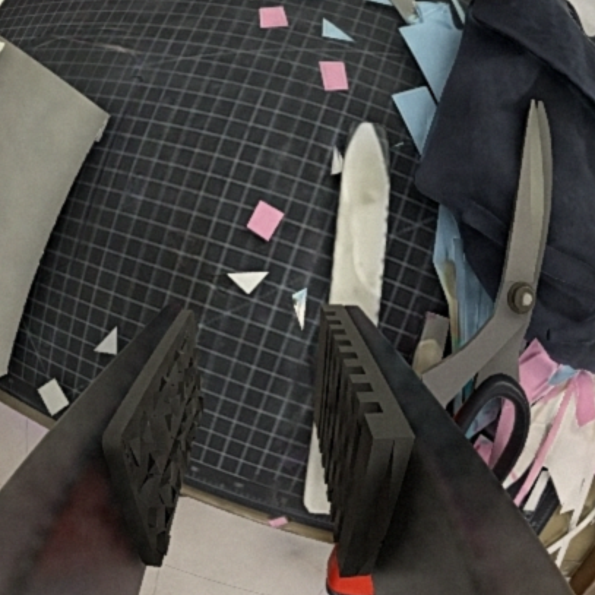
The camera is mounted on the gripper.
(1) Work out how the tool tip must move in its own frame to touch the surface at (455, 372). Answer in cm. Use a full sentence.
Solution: The fingertips will meet the surface at (455, 372) after a gripper-frame move of 7.6 centimeters right, 3.4 centimeters down and 5.7 centimeters forward.
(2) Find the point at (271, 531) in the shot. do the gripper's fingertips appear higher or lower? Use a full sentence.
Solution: In the shot, the gripper's fingertips appear higher than the point at (271, 531).
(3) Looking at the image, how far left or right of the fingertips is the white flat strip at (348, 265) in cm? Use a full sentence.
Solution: Laterally, the white flat strip at (348, 265) lies away from the gripper tips by 3.6 centimeters right.
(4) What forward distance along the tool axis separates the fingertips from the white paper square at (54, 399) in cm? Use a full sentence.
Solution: In the pointing direction, the distance still to close between the jaws and the white paper square at (54, 399) is 9.5 centimeters.
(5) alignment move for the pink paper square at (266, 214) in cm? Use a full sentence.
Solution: The lateral and vertical move bringing the gripper in line with the pink paper square at (266, 214) is 0.0 centimeters right and 2.0 centimeters up.
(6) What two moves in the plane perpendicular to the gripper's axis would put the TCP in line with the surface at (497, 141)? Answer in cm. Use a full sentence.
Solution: To center the surface at (497, 141) on the tool axis, the gripper moves 9.3 centimeters right and 5.9 centimeters up.
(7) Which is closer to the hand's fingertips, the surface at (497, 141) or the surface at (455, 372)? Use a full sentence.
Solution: The hand is nearer to either the surface at (497, 141) or the surface at (455, 372), and that one is the surface at (455, 372).
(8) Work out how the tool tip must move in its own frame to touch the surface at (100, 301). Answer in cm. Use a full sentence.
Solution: Using the gripper's own axes, the move from the fingertips to the surface at (100, 301) is 8.6 centimeters left, 2.1 centimeters down and 10.8 centimeters forward.
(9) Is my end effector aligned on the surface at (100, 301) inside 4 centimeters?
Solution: No
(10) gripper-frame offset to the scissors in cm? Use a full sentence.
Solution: Along the gripper's own axes, the scissors are offset from the fingertips by 10.1 centimeters right, 1.8 centimeters up and 6.1 centimeters forward.
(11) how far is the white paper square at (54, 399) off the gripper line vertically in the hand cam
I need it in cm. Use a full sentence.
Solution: Aligning the fingers with the white paper square at (54, 399), as seen in the wrist camera, takes a vertical move of 7.4 centimeters down.
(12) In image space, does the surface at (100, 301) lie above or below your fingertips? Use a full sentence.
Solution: The surface at (100, 301) appears above the fingertips in the photo.
